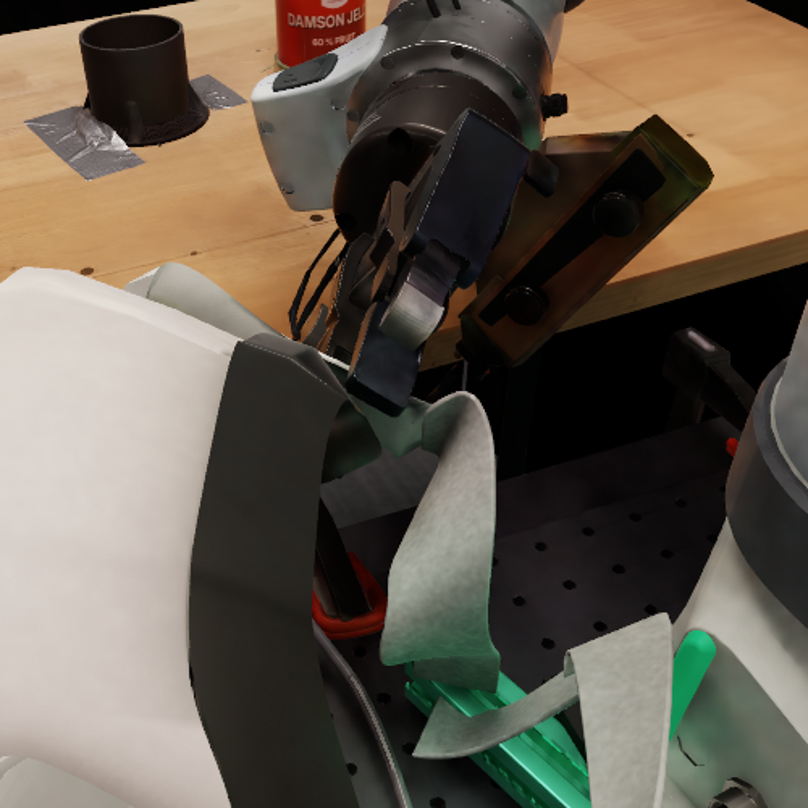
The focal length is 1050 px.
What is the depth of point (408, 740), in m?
0.416
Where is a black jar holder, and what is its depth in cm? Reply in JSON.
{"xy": [138, 65], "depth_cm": 77.7}
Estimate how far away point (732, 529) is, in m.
0.305
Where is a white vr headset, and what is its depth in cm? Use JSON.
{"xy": [5, 661], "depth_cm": 20.6}
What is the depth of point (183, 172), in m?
0.772
